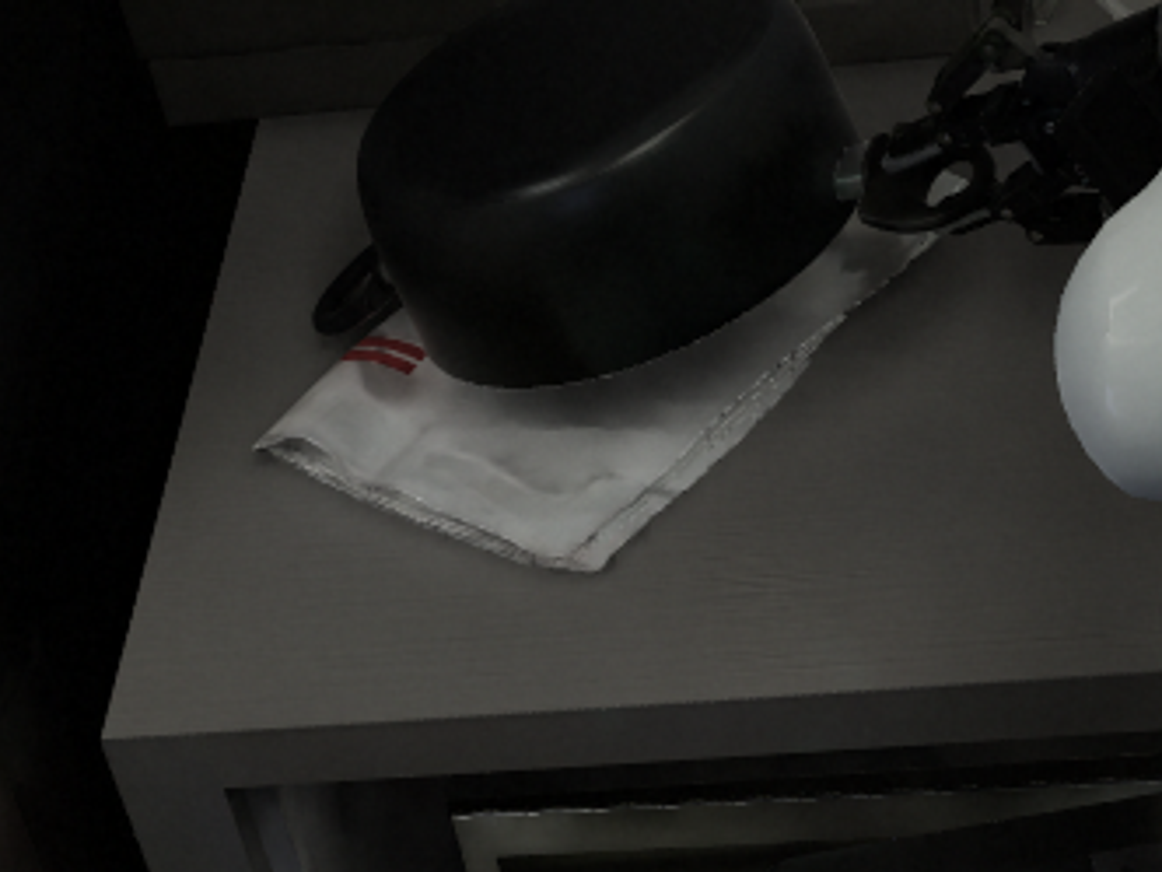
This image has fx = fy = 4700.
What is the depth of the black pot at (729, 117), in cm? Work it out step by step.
True size ≈ 30.4 cm
Edge pixels: (361, 194), (990, 194)
Size in pixels = 990 - 361 = 629 px
Distance from the camera = focal length · true size / size in pixels = 4700 · 30.4 / 629 = 227.2 cm
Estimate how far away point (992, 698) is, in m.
2.165
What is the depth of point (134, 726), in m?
2.239
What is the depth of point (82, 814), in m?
2.411
